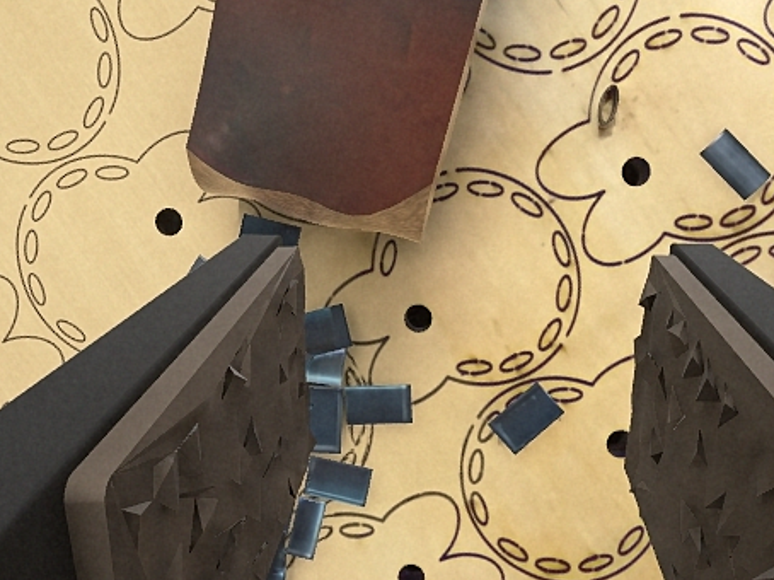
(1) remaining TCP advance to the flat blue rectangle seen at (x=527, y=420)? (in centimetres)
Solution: 19 cm.
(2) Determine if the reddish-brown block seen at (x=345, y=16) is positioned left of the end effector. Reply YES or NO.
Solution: YES.
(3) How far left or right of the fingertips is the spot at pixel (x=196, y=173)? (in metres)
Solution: Left: 0.08 m.
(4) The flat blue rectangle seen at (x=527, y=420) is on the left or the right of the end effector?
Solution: Right.
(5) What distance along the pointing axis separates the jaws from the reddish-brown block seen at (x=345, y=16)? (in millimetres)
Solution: 157 mm.
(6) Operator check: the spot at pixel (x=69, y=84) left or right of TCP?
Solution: Left.
